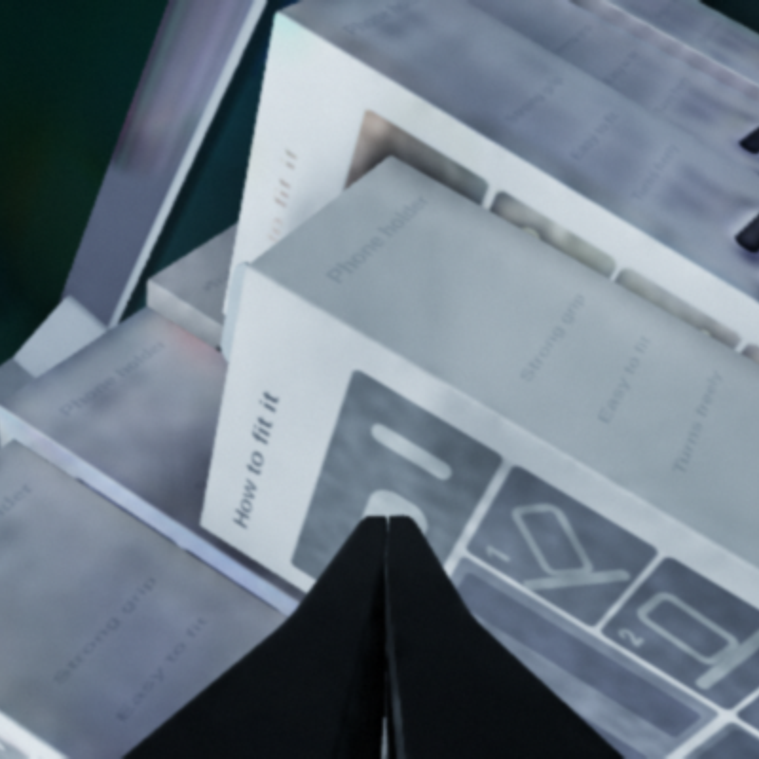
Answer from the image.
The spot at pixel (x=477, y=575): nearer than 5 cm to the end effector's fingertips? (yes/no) Yes
